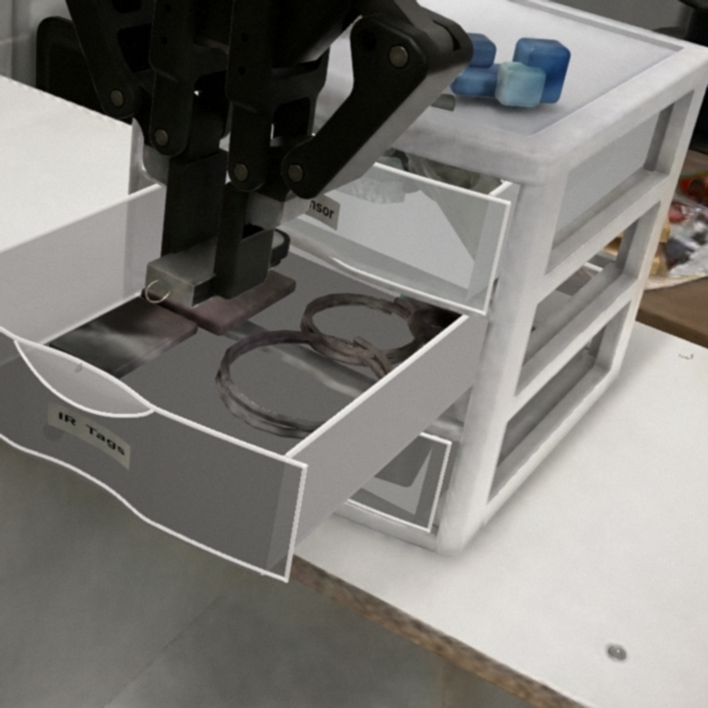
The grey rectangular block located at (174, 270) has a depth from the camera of 35.8cm.
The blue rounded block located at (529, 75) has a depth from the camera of 42.6cm.
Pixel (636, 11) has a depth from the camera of 144.1cm.
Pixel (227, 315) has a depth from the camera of 47.9cm.
